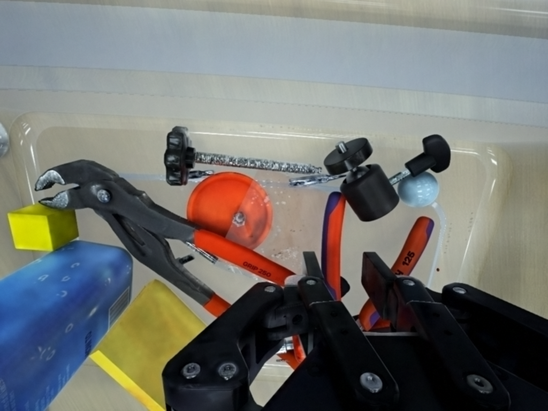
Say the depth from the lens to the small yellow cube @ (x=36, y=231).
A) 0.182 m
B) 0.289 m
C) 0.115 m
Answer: A
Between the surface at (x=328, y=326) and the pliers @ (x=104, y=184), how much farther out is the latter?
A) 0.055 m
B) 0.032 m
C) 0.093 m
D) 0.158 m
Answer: C
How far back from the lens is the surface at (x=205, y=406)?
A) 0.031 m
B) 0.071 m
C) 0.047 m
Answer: B
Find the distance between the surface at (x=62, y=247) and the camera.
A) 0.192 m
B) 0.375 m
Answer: A
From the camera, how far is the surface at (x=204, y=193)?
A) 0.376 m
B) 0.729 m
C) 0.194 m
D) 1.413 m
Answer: C
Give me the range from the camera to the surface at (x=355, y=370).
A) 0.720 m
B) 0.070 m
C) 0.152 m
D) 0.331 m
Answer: B
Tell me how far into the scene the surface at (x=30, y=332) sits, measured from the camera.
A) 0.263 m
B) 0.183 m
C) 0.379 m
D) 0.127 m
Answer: D
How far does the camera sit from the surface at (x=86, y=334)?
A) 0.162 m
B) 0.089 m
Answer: A
